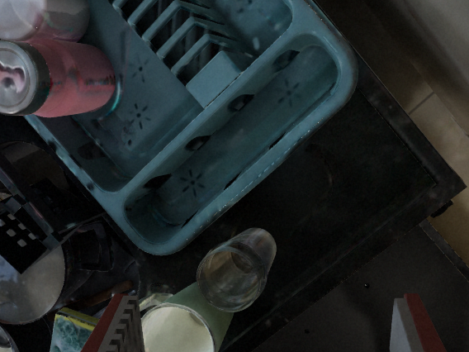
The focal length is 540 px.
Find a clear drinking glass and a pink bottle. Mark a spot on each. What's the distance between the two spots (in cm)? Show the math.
Clear drinking glass: pixel (256, 249), depth ≈ 57.5 cm
Pink bottle: pixel (47, 86), depth ≈ 53.9 cm
Gap across the image ≈ 26.5 cm
Depth gap = 57.5 − 53.9 = 3.6 cm
Total distance = √(gap across the image² + depth gap²) = √(26.5² + 3.6²) = 26.7 cm
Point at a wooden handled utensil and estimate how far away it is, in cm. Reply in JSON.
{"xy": [116, 289], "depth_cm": 86.8}
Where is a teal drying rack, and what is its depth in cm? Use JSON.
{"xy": [271, 26], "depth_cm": 60.9}
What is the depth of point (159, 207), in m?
0.67
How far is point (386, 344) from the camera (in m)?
1.27
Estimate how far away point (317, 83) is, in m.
0.61
